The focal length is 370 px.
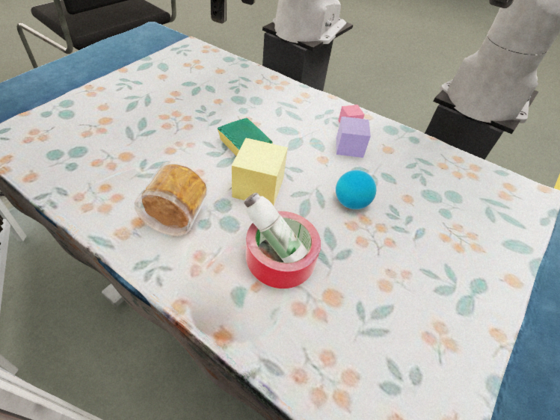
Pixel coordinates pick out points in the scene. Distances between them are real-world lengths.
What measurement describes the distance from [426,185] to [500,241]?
5.57 inches

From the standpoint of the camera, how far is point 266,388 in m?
0.411

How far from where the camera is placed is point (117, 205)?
562 mm

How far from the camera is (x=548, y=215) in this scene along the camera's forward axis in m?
0.632

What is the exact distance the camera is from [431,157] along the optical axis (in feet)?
2.314

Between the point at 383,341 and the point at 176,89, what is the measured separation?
0.644 metres

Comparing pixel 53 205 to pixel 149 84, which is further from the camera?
pixel 149 84

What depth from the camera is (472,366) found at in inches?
17.79

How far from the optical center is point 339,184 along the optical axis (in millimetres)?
578

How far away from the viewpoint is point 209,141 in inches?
26.81

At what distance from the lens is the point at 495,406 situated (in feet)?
1.399

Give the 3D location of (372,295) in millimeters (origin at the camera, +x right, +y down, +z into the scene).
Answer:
(124, 115, 502)

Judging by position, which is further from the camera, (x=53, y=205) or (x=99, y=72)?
(x=99, y=72)

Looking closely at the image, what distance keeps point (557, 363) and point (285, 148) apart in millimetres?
448

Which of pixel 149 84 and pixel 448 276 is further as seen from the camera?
pixel 149 84

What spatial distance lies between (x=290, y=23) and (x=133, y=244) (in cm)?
72.8

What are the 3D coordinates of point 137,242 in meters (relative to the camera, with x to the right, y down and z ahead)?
(-0.206, 0.047, 0.520)

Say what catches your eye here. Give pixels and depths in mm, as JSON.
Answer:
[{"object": "red tape roll", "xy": [297, 271], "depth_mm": 467}, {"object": "clear jar", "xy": [187, 181], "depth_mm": 502}, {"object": "purple cube", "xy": [348, 131], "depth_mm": 655}, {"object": "blue ball", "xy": [348, 193], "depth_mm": 563}, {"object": "yellow cube", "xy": [253, 157], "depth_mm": 558}]
